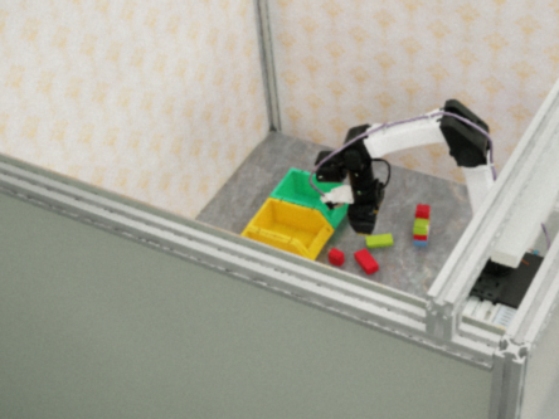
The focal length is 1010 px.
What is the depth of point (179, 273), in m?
1.340
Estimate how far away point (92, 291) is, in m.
1.503
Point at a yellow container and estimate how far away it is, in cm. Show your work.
Location: (302, 230)
Edges: (260, 207), (327, 241)
Apparent size = sqrt((327 - 260)**2 + (241 - 207)**2) = 75 px
Real size ~ 18.6 cm
Distance from the camera = focal length * real size / apparent size = 1010 * 18.6 / 75 = 250.5 cm
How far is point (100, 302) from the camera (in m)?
1.513
